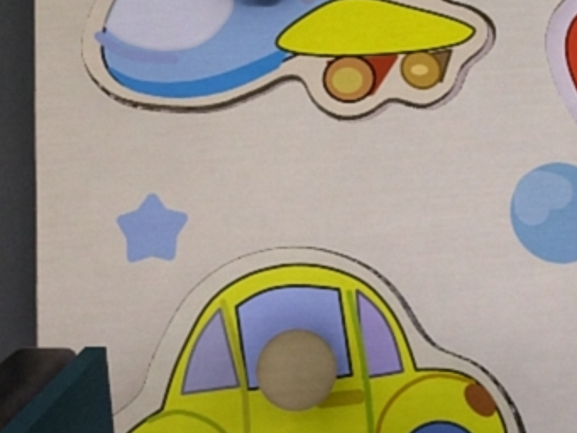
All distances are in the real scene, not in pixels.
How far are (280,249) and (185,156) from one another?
0.03 meters

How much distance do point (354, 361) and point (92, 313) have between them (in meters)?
0.05

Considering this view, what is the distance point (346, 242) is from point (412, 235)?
0.040ft

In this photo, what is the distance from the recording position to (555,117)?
5.58 inches

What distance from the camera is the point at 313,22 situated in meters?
0.15

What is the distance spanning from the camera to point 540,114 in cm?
14.2

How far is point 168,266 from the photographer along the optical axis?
0.15 metres

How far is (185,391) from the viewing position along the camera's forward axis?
0.14 m

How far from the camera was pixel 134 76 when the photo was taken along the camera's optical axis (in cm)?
15.1

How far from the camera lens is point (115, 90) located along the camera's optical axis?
5.96 inches

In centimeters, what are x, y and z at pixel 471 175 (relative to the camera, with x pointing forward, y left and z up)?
(14.2, -3.4, 0.8)

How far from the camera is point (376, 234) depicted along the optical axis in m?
0.14

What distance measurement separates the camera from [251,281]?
14.5cm

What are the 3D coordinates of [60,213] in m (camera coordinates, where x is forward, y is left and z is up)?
(0.151, 0.041, 0.001)

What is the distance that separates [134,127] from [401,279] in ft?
0.19

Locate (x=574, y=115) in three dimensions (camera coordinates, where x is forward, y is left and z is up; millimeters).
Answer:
(144, -56, 20)
